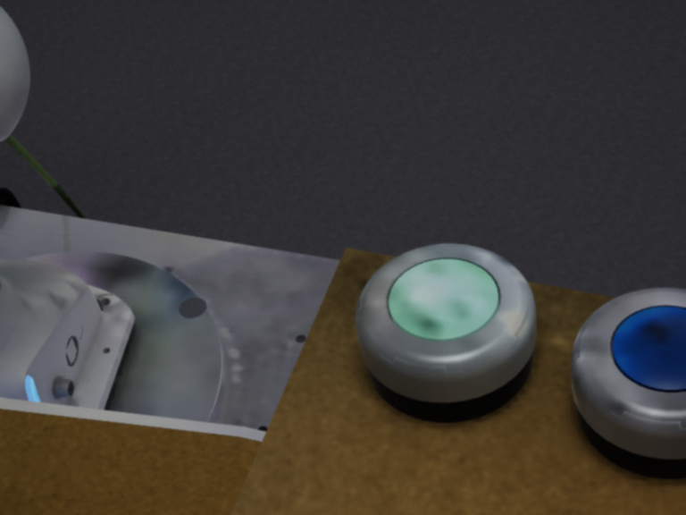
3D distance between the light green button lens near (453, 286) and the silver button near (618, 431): 89 millimetres
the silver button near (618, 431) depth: 526 millimetres
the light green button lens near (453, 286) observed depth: 569 millimetres
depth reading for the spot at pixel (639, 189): 2421 millimetres
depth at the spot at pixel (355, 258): 643 millimetres
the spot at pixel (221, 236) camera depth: 2469 millimetres
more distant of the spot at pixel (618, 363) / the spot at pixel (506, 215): The spot at pixel (506, 215)
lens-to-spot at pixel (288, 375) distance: 1149 millimetres
